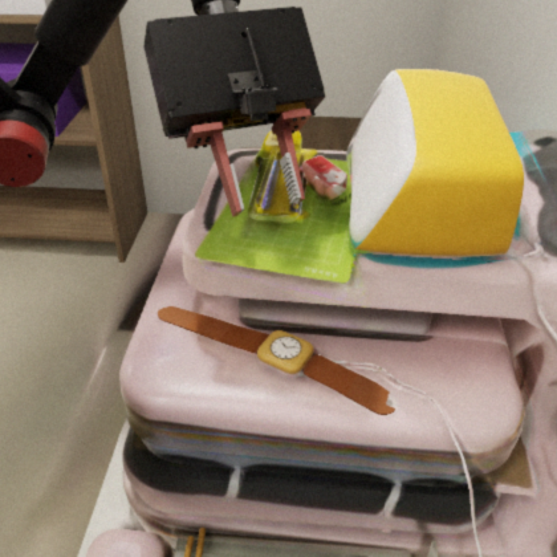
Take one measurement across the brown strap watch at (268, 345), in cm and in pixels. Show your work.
Actual span ≈ 22.9 cm
Opposite edges: (184, 309), (388, 397)
Apparent span = √((388 - 184)² + (397 - 309)²) = 222 px
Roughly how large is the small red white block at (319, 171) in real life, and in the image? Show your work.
Actual span ≈ 5.2 cm
Opposite edges: (307, 159), (342, 194)
Apparent span = √((342 - 307)² + (194 - 159)²) = 49 px
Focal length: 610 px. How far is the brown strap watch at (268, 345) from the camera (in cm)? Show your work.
Depth = focal length × actual span / apparent span = 610 × 22.9 / 222 = 62.9 cm
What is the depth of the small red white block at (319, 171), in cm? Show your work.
Depth = focal length × actual span / apparent span = 610 × 5.2 / 49 = 64.7 cm
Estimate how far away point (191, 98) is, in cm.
49.9
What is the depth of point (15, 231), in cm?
218.2
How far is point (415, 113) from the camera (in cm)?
53.9
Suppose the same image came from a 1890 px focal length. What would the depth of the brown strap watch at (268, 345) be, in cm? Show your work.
Depth = focal length × actual span / apparent span = 1890 × 22.9 / 222 = 195.0 cm
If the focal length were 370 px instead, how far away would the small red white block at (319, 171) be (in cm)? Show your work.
Depth = focal length × actual span / apparent span = 370 × 5.2 / 49 = 39.3 cm
